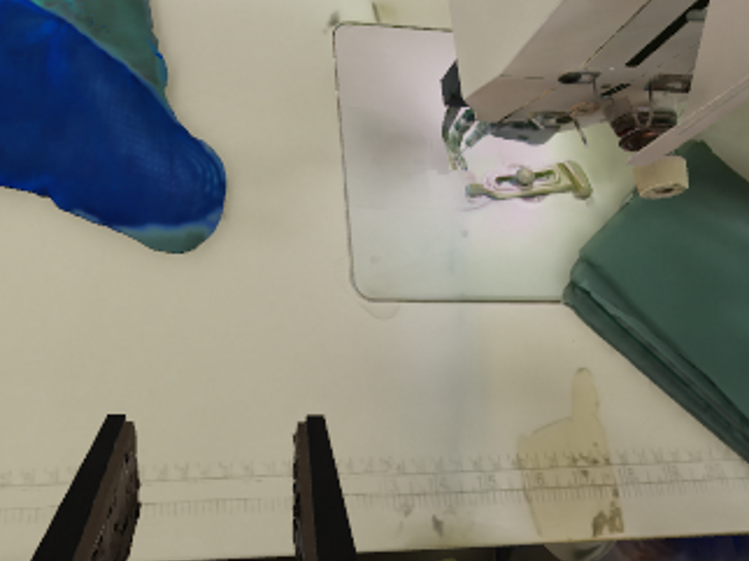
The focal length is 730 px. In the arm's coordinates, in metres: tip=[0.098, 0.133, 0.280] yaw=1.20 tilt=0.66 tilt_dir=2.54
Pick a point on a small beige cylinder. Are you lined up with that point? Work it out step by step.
Small beige cylinder: at (673, 173)
Where the gripper would land if lowered straight down: (173, 486)
Gap right in the image ≈ 0.189 m
Gap up in the image ≈ 0.116 m
Image right, in the arm's axes = (cos(yaw), sin(yaw)) = (cos(1.20), sin(1.20)) = (0.362, 0.932)
Image up, in the arm's axes = (-sin(yaw), cos(yaw)) = (-0.932, 0.362)
Move = gap right × image right + gap up × image up = 0.189 × (0.362, 0.932) + 0.116 × (-0.932, 0.362) = (-0.040, 0.218) m
Target = tip + move = (0.098, 0.133) + (-0.040, 0.218) = (0.058, 0.351) m
Length of the move = √((-0.040)² + 0.218²) = 0.222 m
Lined up (within 0.02 m)? 0.222 ≥ 0.02, so no
